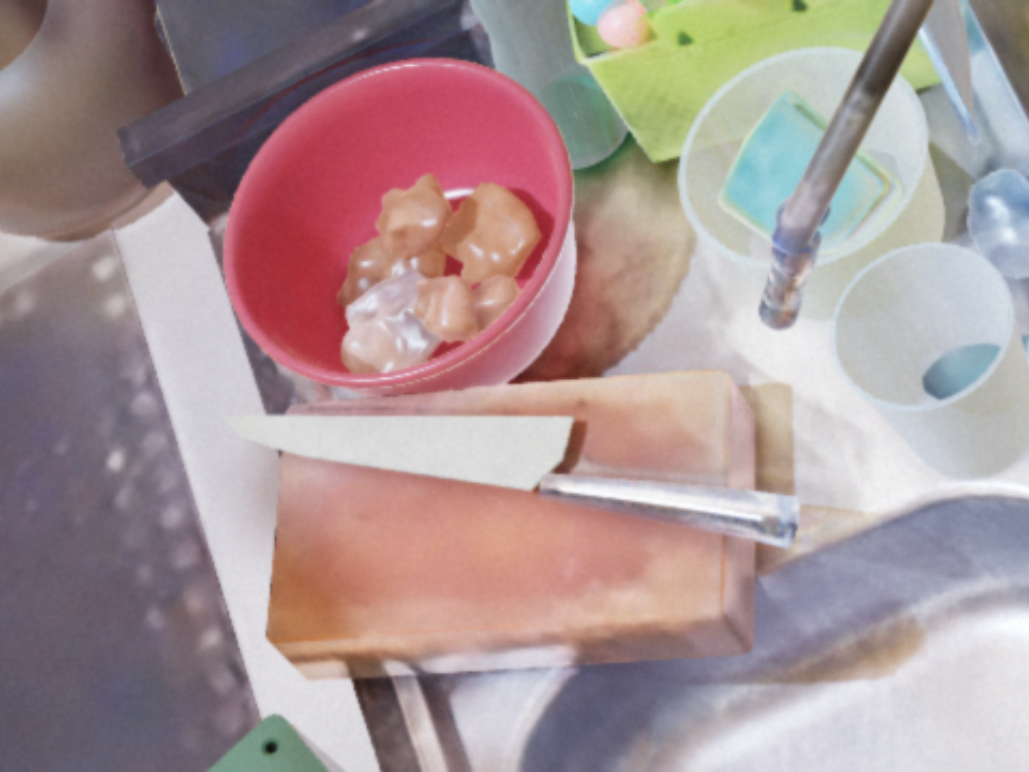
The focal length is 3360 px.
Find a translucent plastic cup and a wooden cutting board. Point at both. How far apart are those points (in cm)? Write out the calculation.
Translucent plastic cup: at (991, 419), depth ~ 164.5 cm
Wooden cutting board: at (564, 567), depth ~ 169.7 cm
Offset in the image plane ~ 22.1 cm
Depth offset = 169.7 - 164.5 = 5.2 cm
Straight-line distance = sqrt(offset in the image plane**2 + depth offset**2) = sqrt(22.1**2 + 5.2**2) = 22.7 cm
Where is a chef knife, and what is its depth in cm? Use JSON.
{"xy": [446, 442], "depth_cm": 174.2}
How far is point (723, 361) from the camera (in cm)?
178.7
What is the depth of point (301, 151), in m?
1.848
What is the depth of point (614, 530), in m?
1.700
